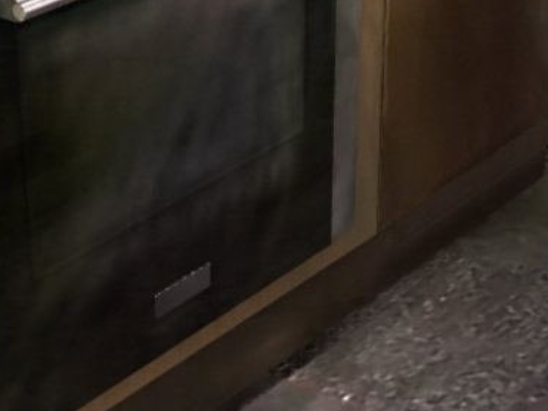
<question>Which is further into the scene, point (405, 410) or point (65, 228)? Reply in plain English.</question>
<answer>As for point (405, 410) and point (65, 228), the farther away is point (405, 410).</answer>
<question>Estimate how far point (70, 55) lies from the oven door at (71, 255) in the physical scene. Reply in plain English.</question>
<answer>The vector from the oven door at (71, 255) to point (70, 55) has a length of 0.19m.</answer>
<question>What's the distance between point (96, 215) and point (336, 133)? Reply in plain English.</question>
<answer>As the crow flies, point (96, 215) to point (336, 133) is 0.37m.</answer>
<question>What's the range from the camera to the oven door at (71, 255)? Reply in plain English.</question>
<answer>Relative to the camera, the oven door at (71, 255) sits at a depth of 1.39m.</answer>
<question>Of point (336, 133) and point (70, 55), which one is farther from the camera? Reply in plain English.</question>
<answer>Measured from the camera, the farther of point (70, 55) and point (336, 133) is point (336, 133).</answer>
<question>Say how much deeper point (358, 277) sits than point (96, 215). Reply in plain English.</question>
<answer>The distance from the camera to point (358, 277) exceeds that to point (96, 215) by 0.51m.</answer>
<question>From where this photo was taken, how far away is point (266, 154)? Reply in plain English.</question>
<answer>The distance between the camera and point (266, 154) comes out to 1.60m.</answer>
